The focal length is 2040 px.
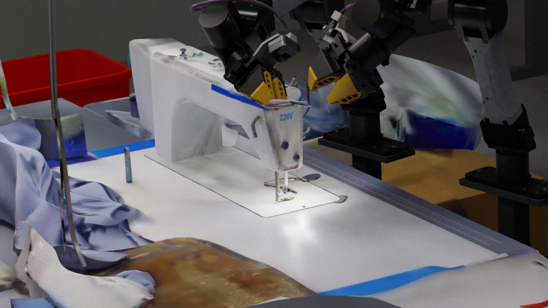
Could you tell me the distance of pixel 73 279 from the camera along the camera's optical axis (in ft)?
11.109

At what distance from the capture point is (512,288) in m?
3.401

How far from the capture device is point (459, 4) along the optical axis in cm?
368.0

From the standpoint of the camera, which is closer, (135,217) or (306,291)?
(306,291)

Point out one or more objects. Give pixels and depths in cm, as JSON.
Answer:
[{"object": "white sewing machine", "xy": [187, 125], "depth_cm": 412.7}, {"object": "white rag", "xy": [43, 279], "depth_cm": 338.4}]

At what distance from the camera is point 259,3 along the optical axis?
3.631 meters

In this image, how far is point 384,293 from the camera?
11.062ft

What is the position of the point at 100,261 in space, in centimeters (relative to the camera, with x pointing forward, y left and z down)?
(351.5, 29.9, 18.6)

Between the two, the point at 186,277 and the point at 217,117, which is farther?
the point at 217,117

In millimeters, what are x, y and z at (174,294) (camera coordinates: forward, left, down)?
(3405, 167, 235)

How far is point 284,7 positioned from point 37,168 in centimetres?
55.0

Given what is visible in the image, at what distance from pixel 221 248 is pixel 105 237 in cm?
23.6

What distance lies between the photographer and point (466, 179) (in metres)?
3.927

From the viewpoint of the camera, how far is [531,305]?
3.359 m

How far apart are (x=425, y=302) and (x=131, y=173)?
2.890ft

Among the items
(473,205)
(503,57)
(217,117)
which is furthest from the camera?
(473,205)

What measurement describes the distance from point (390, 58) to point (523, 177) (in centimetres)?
163.6

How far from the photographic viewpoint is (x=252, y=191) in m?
3.934
